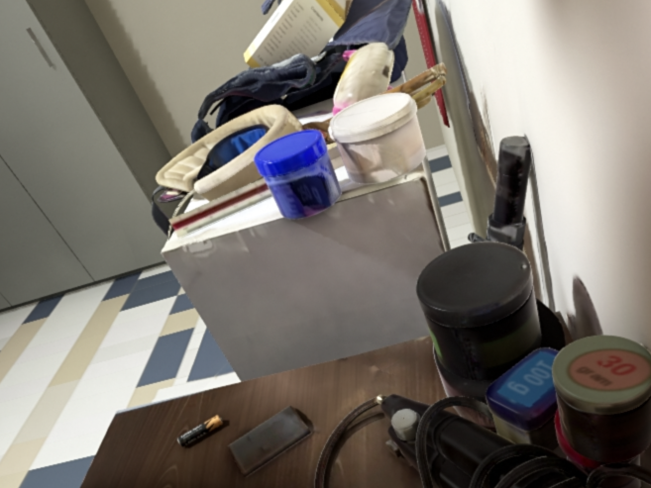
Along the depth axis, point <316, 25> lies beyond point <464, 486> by 0.57 metres.
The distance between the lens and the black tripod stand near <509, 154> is 0.50 metres.
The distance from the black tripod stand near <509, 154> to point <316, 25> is 0.52 metres.
